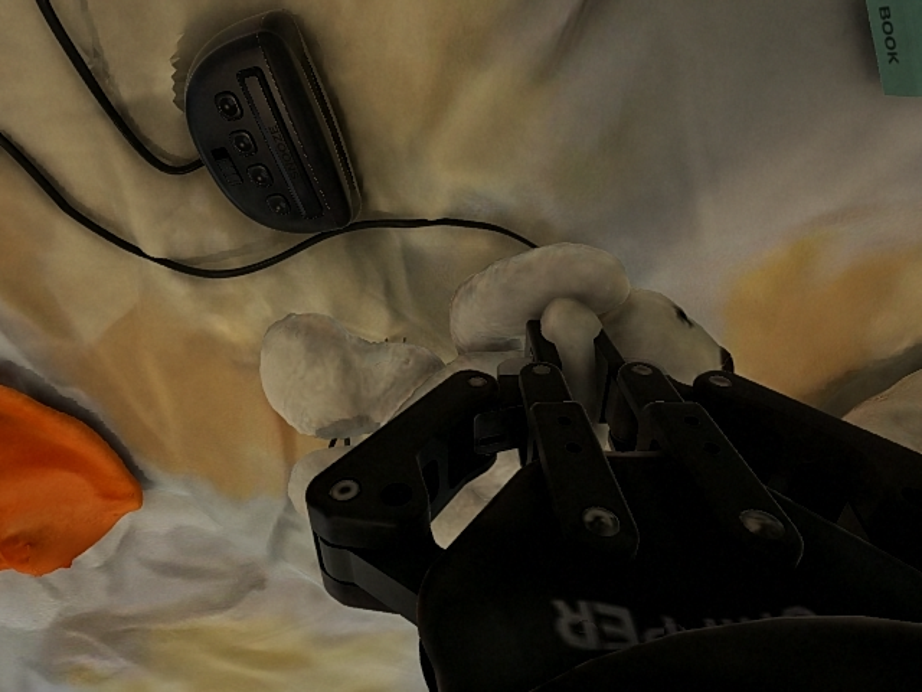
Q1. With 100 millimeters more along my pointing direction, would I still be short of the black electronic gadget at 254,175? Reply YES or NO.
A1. NO.

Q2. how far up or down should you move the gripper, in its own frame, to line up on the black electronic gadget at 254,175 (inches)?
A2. The gripper should go 2.1 inches up.

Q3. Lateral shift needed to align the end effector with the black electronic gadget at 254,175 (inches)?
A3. Around 5.6 inches left.

